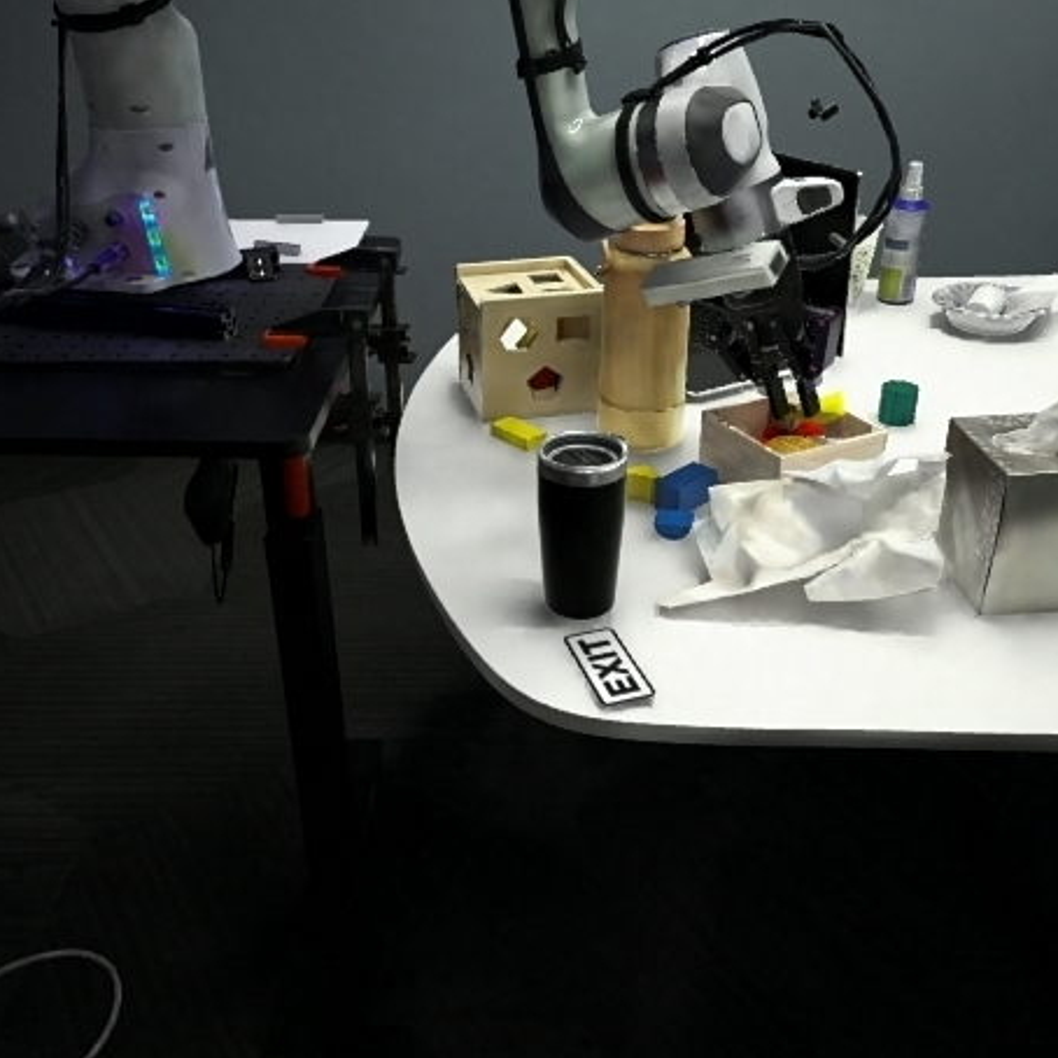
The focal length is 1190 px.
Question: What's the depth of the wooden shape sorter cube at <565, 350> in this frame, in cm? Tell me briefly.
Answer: 131.1 centimetres.

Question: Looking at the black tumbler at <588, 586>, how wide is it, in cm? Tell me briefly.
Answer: Approximately 6.5 centimetres.

